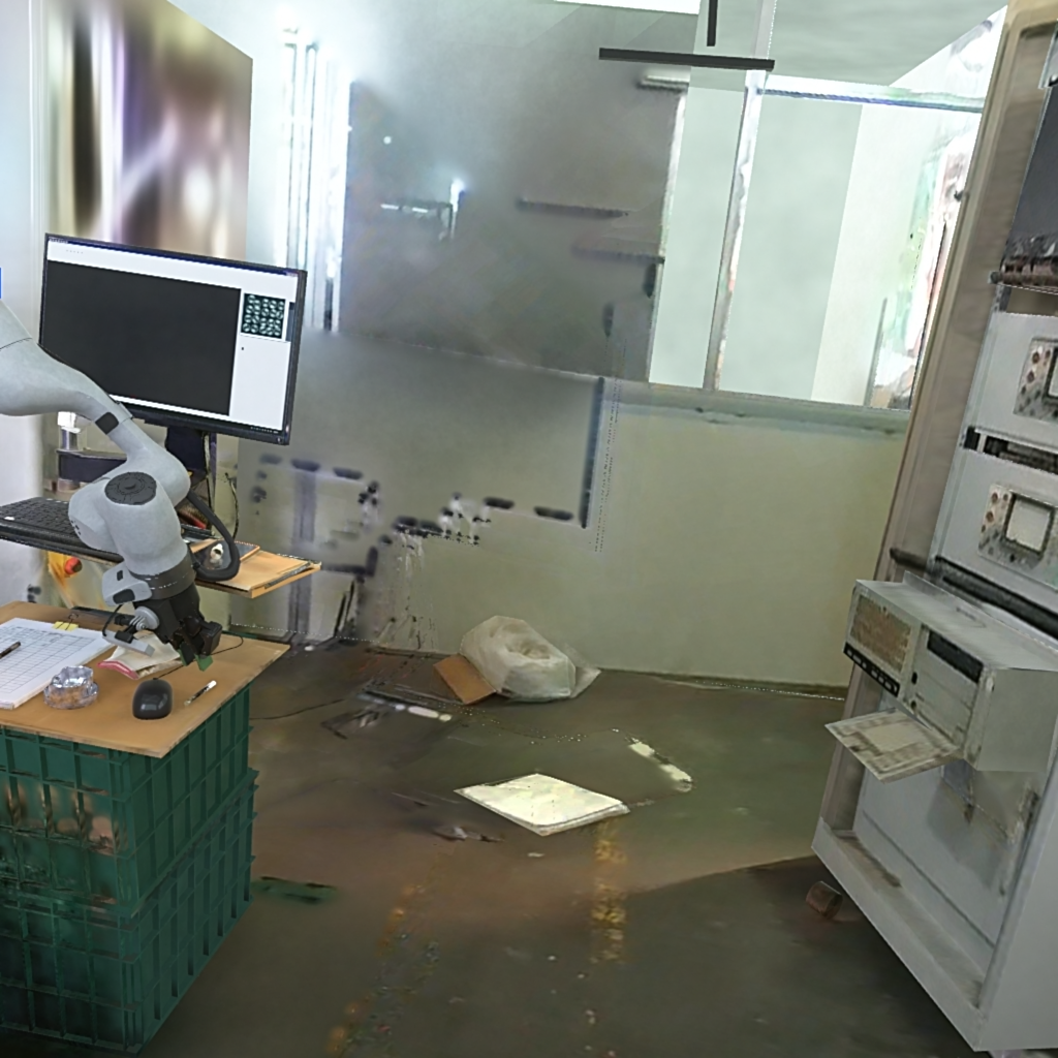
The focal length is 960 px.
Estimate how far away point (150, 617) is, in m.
1.417
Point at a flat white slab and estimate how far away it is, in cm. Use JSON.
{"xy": [511, 797], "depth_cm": 250.2}
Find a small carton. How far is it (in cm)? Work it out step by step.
Position in the image: (459, 686)
Edge pixels: (436, 663), (475, 701)
Size in the image = √((475 − 436)² + (701 − 663)²) = 54 px
Real size ≈ 18.0 cm
Distance = focal length × real size ÷ size in the image = 960 × 18.0 ÷ 54 = 320.0 cm
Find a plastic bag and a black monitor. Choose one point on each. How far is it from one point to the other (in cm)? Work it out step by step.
Plastic bag: at (494, 651), depth ≈ 308.5 cm
Black monitor: at (129, 333), depth ≈ 183.4 cm
Gap in the image plane ≈ 100.7 cm
Depth gap = 308.5 − 183.4 = 125.1 cm
Distance = √(gap in the image plane² + depth gap²) = √(100.7² + 125.1²) = 160.6 cm
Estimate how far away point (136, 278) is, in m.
1.815
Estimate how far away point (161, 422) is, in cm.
184.4
